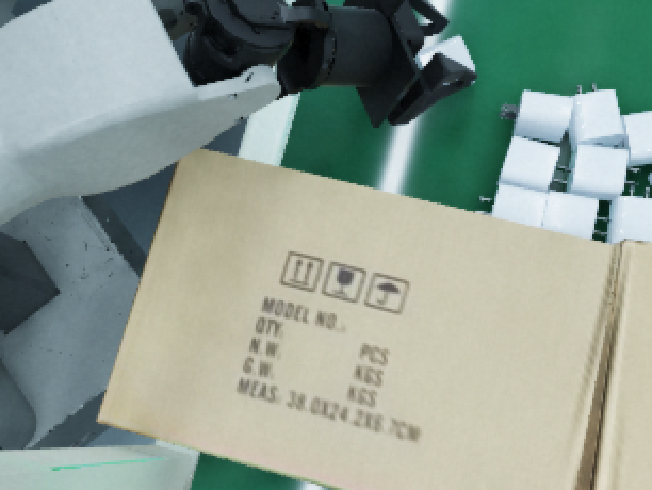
**How much distance separates the camera from the spot at (369, 450), in cm?**
~45.5 cm

**Need depth of the brown cardboard box at (429, 337) from the camera. Report lengths in cm.**
~47.6 cm

**Range to the spot at (429, 143), in cm?**
~59.3 cm

**What's the distance from my viewpoint to the white charger plug at (561, 205), in cm?**
~53.0 cm

**Estimate depth: the spot at (209, 222). Report lengths in cm.**
~52.8 cm

